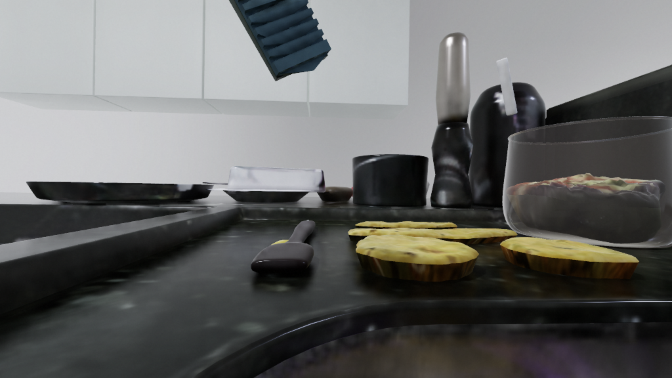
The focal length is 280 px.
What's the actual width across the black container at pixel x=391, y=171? 0.094m
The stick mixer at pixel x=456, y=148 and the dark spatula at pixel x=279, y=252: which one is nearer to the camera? the dark spatula
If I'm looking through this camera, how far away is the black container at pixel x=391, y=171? 0.502m
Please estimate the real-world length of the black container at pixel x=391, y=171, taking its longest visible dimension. 0.142m
